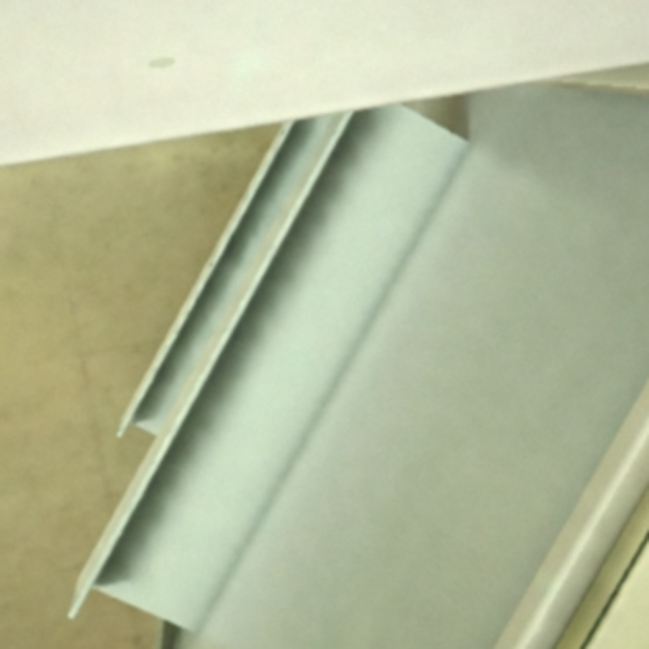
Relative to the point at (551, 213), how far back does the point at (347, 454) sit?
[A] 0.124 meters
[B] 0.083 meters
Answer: A
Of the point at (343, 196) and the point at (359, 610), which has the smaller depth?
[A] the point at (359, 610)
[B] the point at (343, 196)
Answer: A
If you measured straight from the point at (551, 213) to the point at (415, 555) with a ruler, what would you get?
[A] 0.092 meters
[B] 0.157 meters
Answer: B
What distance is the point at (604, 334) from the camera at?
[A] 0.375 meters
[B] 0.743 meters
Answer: A
